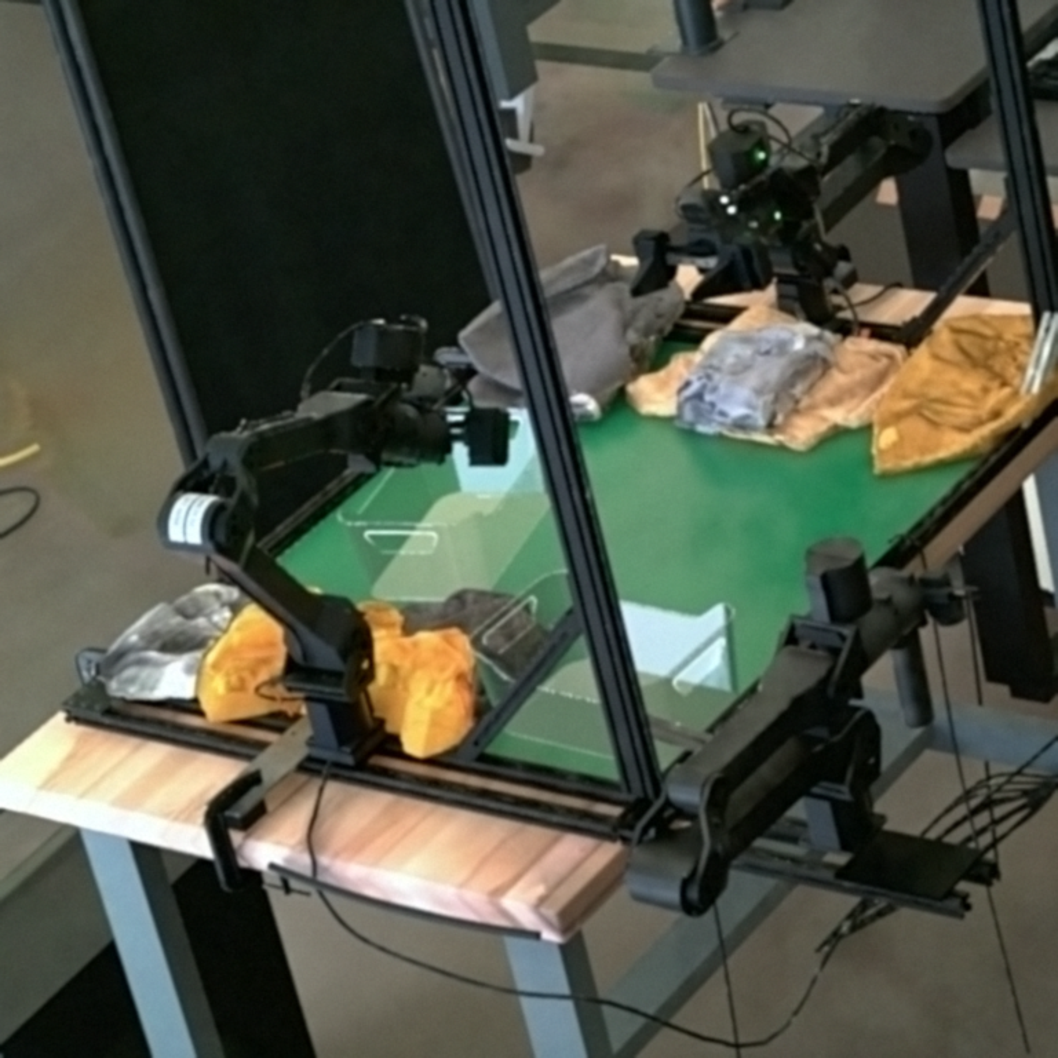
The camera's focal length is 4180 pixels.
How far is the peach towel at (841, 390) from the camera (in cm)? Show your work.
Actual span ~ 19.6 cm
Endpoints: (768, 442), (904, 347)
Span in pixels = sqrt((904 - 768)**2 + (442 - 347)**2) = 166 px
Depth = focal length * actual span / span in pixels = 4180 * 19.6 / 166 = 493.5 cm
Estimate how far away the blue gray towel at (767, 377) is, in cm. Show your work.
Actual span ~ 16.5 cm
Endpoints: (680, 384), (824, 373)
Span in pixels = sqrt((824 - 680)**2 + (384 - 373)**2) = 144 px
Depth = focal length * actual span / span in pixels = 4180 * 16.5 / 144 = 479.0 cm
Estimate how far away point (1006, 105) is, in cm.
454.3
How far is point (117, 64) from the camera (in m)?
6.00
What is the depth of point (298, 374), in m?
6.29
